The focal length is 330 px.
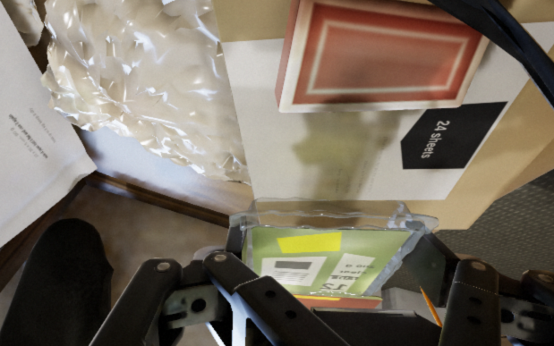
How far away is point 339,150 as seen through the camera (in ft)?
0.60

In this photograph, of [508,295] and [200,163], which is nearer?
[508,295]

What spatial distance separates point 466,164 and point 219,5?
16.1 centimetres

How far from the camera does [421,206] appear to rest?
232mm

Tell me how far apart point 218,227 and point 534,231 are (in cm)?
134.1

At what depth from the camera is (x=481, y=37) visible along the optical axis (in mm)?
97

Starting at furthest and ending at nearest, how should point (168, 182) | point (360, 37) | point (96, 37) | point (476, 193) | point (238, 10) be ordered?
1. point (168, 182)
2. point (476, 193)
3. point (96, 37)
4. point (238, 10)
5. point (360, 37)

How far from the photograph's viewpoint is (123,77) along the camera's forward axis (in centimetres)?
19.3

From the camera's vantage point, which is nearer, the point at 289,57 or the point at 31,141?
the point at 289,57

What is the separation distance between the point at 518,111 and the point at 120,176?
16.57 inches

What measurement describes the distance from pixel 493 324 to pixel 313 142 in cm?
11.4

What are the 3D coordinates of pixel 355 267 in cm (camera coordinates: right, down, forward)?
(4.2, 5.0, 17.7)

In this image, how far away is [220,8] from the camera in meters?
0.12

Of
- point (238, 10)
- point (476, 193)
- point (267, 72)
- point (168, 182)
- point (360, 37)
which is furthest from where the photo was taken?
point (168, 182)

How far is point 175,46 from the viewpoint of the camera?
168 millimetres

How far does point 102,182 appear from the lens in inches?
18.38

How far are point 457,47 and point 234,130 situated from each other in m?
0.15

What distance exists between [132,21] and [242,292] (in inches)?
5.58

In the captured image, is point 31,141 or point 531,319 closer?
point 531,319

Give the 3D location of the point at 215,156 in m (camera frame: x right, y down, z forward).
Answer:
(-0.047, -0.012, 0.243)

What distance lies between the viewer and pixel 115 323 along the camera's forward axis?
8.2 centimetres

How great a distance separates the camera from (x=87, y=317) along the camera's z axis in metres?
0.29

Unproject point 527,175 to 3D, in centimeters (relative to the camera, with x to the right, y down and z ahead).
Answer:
(19.9, 0.2, 26.8)
